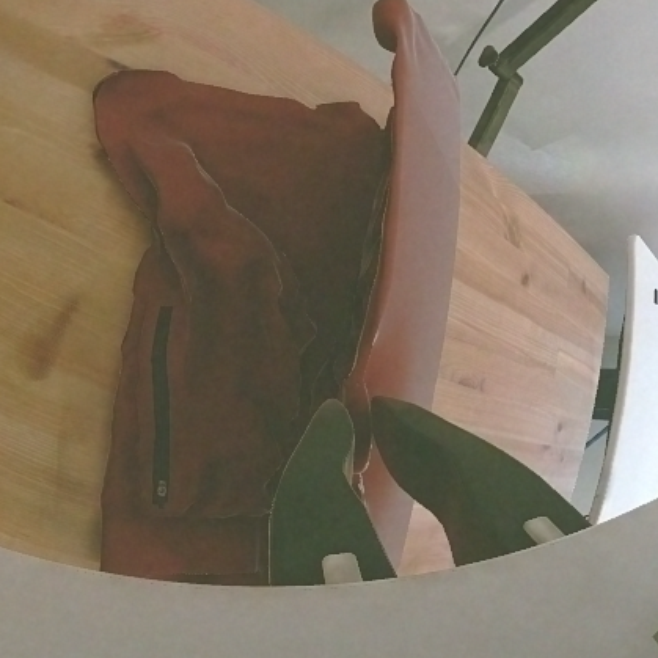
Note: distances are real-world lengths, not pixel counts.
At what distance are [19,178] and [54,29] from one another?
130 mm

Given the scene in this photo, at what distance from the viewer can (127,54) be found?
0.258 metres

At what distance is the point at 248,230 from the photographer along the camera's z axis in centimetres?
28.5

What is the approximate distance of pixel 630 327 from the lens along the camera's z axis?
735 millimetres

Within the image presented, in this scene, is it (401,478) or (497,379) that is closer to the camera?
(401,478)

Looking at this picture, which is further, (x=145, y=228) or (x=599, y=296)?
(x=599, y=296)

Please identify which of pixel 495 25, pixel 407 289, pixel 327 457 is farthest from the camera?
pixel 495 25

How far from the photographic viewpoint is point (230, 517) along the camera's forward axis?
29.4 centimetres

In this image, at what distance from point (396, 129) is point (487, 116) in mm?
456

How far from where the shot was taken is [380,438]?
14.5 centimetres

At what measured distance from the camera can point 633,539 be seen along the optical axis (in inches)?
2.05

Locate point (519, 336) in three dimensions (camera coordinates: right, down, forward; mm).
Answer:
(243, 18, 518)

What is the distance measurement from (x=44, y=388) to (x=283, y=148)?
0.263 m

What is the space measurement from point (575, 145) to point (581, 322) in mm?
428

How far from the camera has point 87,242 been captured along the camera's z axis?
0.842ft

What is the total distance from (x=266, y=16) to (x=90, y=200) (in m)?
0.242

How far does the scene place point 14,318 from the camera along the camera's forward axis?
0.233 meters

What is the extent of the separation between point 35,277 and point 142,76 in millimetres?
169

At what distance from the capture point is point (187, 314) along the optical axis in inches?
10.61

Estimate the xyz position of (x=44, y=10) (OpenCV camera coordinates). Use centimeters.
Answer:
(-22.1, -24.4, 21.4)

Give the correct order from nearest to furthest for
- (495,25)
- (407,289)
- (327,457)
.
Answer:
(327,457)
(407,289)
(495,25)

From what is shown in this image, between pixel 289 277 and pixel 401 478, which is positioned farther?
pixel 289 277

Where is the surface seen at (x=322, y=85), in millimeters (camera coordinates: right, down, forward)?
(-1, -224, 354)
